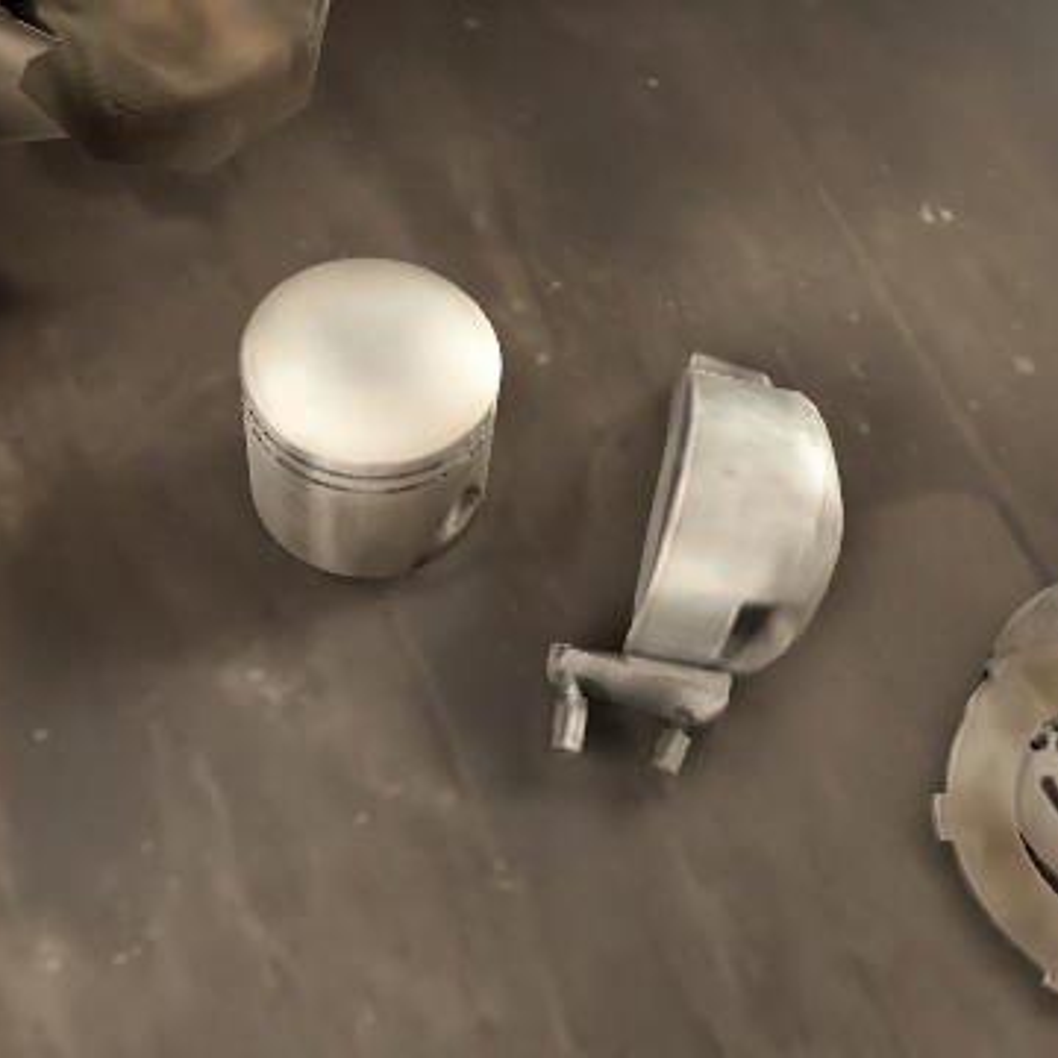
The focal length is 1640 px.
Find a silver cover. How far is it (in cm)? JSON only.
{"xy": [747, 580], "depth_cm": 38.1}
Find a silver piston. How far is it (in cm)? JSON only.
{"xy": [374, 354], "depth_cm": 37.6}
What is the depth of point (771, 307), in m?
0.478
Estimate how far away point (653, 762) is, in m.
0.390
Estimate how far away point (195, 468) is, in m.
0.415
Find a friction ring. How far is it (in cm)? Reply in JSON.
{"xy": [997, 715], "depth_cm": 41.9}
